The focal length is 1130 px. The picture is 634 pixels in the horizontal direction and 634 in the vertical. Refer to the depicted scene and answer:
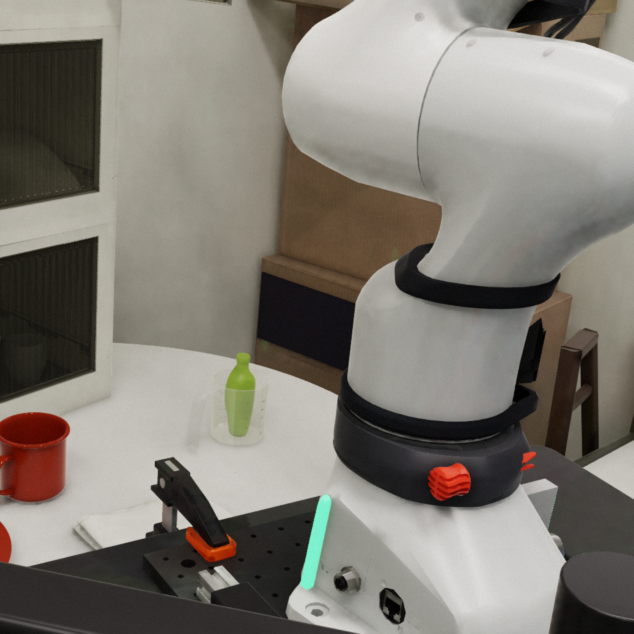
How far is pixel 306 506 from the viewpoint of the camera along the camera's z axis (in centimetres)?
97.0

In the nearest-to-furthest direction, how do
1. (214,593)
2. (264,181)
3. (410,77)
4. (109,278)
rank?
(410,77) < (214,593) < (109,278) < (264,181)

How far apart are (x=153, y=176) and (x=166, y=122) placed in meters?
0.100

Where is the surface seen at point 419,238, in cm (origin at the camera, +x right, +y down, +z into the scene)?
(19.3, -14.9, 212.4)

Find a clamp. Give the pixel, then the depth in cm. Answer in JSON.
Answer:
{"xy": [173, 480], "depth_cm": 89.9}

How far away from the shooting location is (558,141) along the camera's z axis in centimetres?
60.1

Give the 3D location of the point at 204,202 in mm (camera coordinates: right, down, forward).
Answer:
(-215, -219, 2158)

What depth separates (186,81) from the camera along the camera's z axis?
2.031 m

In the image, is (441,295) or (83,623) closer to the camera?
(83,623)

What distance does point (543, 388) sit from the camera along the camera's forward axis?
2280 millimetres

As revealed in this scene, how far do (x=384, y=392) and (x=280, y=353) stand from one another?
1.645 m

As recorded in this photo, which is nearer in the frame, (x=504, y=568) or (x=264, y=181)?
(x=504, y=568)

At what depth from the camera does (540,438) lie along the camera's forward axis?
2.344m

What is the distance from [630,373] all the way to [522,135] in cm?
177.2

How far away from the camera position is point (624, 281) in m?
2.252

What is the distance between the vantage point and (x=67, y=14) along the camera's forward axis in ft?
4.578

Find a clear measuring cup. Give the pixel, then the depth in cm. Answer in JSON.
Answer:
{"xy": [234, 426], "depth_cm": 152.8}

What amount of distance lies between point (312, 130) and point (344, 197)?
4.918ft

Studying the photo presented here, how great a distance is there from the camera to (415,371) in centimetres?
68.9
